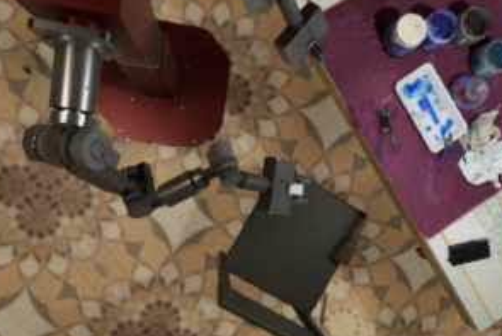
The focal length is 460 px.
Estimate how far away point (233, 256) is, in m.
1.88
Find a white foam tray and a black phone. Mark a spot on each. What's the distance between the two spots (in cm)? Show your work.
White foam tray: at (456, 132), depth ≈ 162.1 cm
Black phone: at (479, 253), depth ≈ 167.4 cm
Offset across the image ≈ 44.4 cm
Depth offset = 167.4 − 162.1 = 5.3 cm
Distance = √(offset across the image² + depth offset²) = √(44.4² + 5.3²) = 44.7 cm
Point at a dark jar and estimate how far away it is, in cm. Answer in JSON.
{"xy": [475, 24], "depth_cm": 155.3}
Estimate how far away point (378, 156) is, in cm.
159.9
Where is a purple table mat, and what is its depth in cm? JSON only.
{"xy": [366, 74], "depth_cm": 157.0}
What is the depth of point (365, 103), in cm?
157.7
